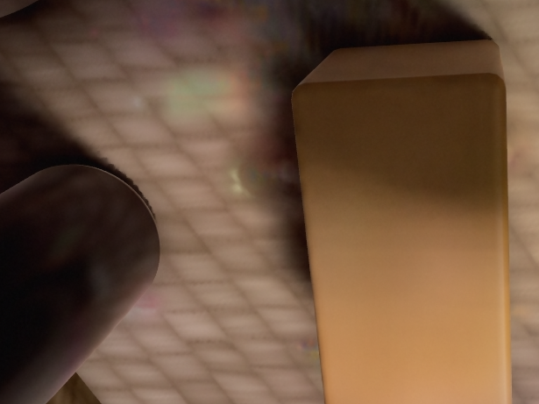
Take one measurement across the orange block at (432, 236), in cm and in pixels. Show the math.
Real span ≈ 3.4 cm
Endpoints: (306, 239), (509, 235)
Span in the image = √((509 - 306)² + (239 - 235)²) = 203 px
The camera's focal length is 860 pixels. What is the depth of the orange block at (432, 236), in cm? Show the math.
Depth = focal length × real span / span in the image = 860 × 3.4 / 203 = 14.4 cm
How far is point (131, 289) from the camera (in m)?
0.177
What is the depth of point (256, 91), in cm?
18.1
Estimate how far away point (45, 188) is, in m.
0.172
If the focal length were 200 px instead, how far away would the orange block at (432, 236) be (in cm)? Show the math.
Depth = focal length × real span / span in the image = 200 × 3.4 / 203 = 3.3 cm
